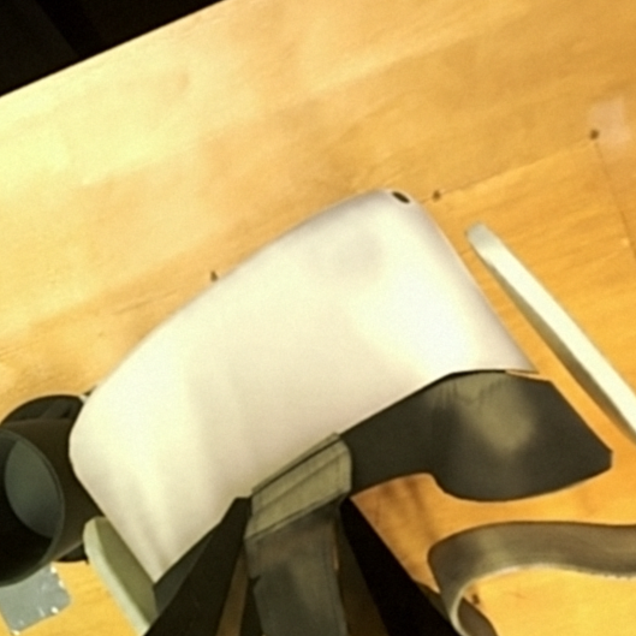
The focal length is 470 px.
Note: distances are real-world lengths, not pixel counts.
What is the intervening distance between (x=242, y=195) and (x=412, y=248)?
166 millimetres

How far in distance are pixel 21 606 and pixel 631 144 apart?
45.0 cm

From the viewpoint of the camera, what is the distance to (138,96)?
29.7 centimetres

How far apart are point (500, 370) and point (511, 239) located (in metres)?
0.140

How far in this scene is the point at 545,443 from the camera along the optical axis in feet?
0.415

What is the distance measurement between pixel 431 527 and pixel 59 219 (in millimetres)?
290

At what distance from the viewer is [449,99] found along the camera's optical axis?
295 mm

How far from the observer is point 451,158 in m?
0.291

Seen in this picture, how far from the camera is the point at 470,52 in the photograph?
0.978ft

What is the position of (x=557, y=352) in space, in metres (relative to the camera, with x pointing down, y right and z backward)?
(0.015, 0.079, -0.169)

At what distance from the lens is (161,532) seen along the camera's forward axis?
0.455ft

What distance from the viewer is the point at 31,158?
293 millimetres

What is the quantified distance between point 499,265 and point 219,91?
217 millimetres

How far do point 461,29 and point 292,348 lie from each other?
244 mm

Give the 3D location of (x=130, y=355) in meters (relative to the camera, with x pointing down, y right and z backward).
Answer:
(0.014, -0.063, -0.150)

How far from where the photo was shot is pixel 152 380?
0.143m

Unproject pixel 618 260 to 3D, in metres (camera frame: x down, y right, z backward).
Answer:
(-0.026, 0.160, -0.284)

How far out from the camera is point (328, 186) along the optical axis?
0.951 ft
